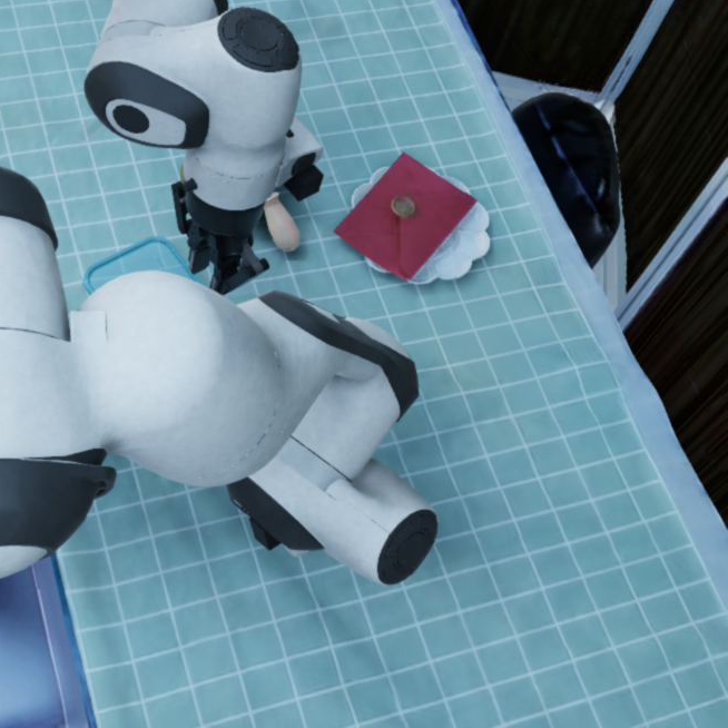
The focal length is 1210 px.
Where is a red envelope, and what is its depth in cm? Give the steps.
Position in the image: (405, 214)
Edges: (371, 187), (439, 245)
Size in the image = √((439 - 371)² + (245 - 187)²) = 89 px
True size ≈ 11.2 cm
Distance = focal length × true size / size in the image = 1210 × 11.2 / 89 = 152.3 cm
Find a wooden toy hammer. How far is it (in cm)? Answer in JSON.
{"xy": [288, 237], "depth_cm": 142.9}
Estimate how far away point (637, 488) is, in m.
1.363
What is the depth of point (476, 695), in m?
1.215
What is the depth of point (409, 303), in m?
1.443
